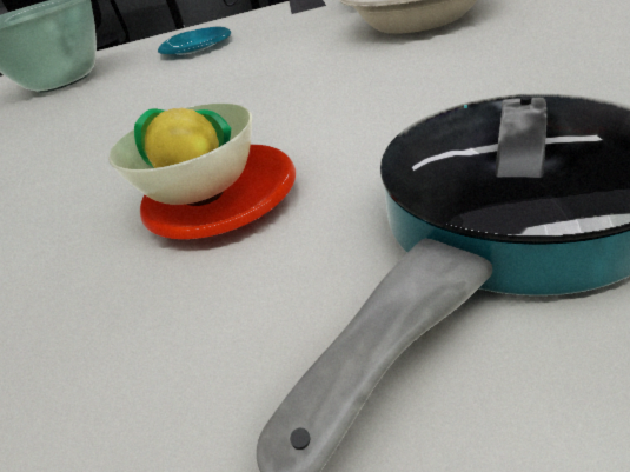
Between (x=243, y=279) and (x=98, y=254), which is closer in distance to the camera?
(x=243, y=279)

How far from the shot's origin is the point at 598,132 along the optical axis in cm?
16.7

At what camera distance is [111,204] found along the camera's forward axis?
28.3 centimetres

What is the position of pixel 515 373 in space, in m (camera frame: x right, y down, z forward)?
(0.064, 0.044, 0.140)

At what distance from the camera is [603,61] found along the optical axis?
30.7 cm

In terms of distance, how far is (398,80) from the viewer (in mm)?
353

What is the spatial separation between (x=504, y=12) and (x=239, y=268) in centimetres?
39.3

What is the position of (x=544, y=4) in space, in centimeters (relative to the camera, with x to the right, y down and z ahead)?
(21.8, -22.0, 43.0)

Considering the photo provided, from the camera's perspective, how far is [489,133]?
0.595 feet

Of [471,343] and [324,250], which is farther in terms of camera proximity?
[324,250]

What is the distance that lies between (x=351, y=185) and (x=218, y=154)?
0.076 meters

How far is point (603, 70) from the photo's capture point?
297 mm

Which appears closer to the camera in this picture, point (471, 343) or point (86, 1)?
point (471, 343)

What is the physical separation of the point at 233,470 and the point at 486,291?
0.111 metres

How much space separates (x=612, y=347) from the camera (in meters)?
0.141

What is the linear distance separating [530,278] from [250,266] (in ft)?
0.388

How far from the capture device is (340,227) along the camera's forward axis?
8.53 inches
